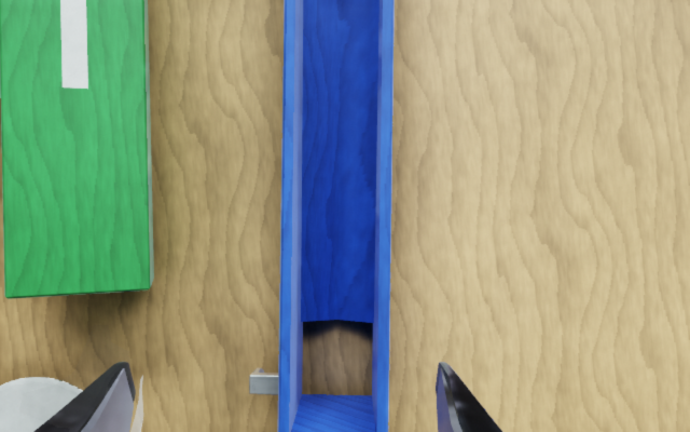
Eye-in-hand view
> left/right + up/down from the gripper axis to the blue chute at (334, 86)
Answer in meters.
0.01 m to the right, then 0.04 m up
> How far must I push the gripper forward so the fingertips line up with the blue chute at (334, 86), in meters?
0.08 m
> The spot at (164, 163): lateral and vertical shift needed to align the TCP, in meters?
0.05 m to the left, then 0.02 m up
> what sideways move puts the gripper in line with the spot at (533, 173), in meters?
0.07 m to the right
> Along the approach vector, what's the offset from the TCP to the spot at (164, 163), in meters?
0.08 m
